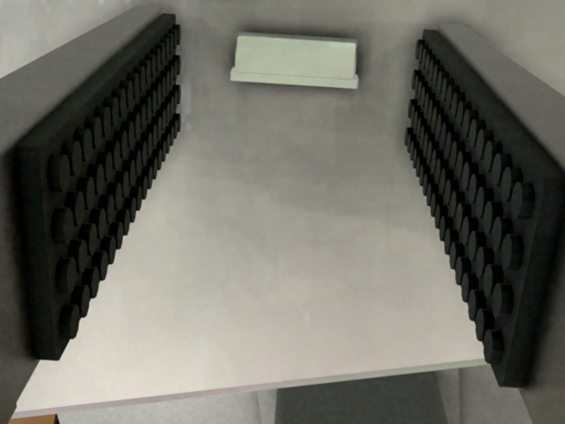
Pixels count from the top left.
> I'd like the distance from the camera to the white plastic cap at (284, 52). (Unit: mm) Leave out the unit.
138
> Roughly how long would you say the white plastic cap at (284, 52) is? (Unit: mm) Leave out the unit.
21
